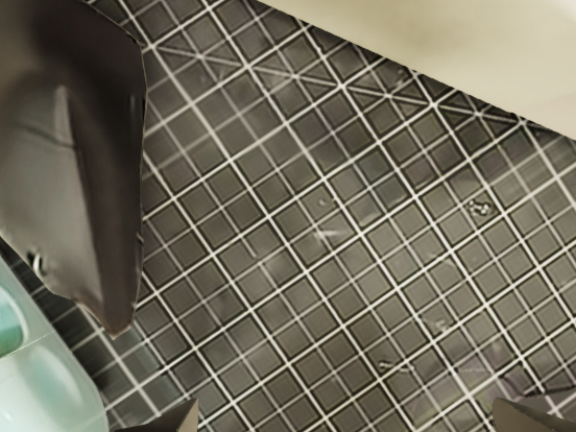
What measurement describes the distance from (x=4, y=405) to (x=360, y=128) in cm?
15.3

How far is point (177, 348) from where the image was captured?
0.255 metres

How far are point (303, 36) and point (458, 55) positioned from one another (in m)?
0.065

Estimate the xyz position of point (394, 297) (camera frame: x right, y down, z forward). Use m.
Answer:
(0.041, 0.031, 0.262)

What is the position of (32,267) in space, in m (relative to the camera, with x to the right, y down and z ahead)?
(-0.077, 0.016, 0.205)

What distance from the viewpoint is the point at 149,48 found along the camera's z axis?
249 millimetres

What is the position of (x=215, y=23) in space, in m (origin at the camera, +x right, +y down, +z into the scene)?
(-0.027, -0.071, 0.251)

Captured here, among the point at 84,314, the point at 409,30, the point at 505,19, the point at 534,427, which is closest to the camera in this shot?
the point at 534,427

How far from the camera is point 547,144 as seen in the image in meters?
0.266

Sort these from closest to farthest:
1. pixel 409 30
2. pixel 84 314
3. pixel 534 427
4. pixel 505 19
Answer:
pixel 534 427 → pixel 505 19 → pixel 409 30 → pixel 84 314

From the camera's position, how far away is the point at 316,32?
0.255 m

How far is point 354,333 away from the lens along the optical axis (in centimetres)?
26.1

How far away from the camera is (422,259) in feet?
0.861

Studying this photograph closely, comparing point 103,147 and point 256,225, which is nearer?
point 103,147

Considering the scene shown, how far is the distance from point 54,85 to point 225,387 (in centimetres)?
12.8

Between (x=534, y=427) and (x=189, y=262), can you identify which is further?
(x=189, y=262)

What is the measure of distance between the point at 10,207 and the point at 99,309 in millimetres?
41

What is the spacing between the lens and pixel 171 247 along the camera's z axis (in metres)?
0.253

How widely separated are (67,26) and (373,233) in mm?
131

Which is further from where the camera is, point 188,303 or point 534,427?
point 188,303

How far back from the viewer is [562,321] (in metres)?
0.269

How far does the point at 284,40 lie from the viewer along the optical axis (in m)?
0.254

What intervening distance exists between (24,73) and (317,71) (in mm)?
107
